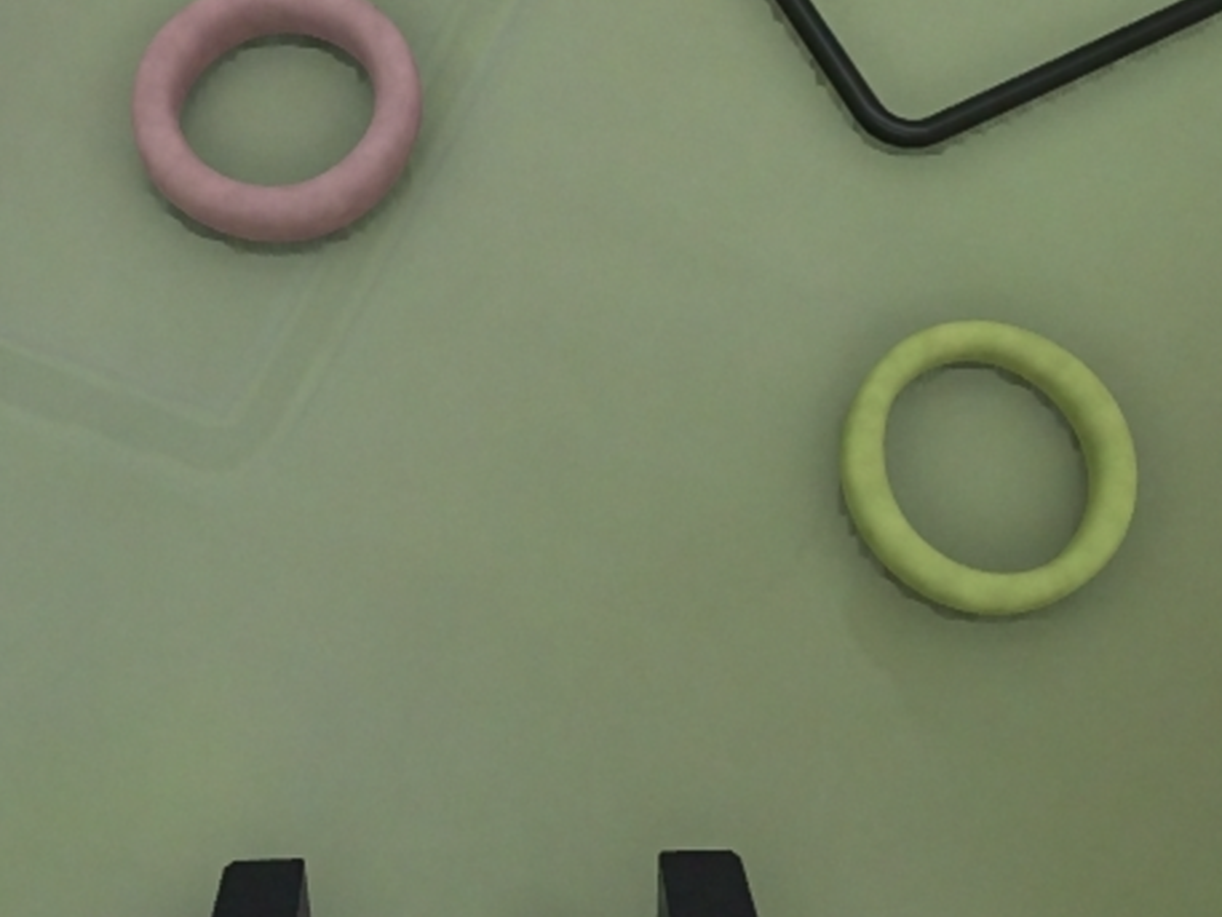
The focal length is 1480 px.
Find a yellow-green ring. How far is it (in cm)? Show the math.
Location: (1111, 528)
Opposite edges: (879, 359), (1094, 574)
Size in the image = √((1094 - 879)² + (574 - 359)²) = 304 px
True size ≈ 3.8 cm
Depth = focal length × true size / size in the image = 1480 × 3.8 / 304 = 18.5 cm
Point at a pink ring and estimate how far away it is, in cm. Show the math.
Location: (319, 12)
Opposite edges: (131, 109), (422, 109)
Size in the image = 422 - 131 = 291 px
True size ≈ 4.1 cm
Depth = focal length × true size / size in the image = 1480 × 4.1 / 291 = 20.9 cm
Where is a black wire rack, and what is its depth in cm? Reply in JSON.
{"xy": [969, 108], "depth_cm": 21.4}
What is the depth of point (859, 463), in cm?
19.2
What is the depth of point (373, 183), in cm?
20.7
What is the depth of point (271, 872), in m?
0.13
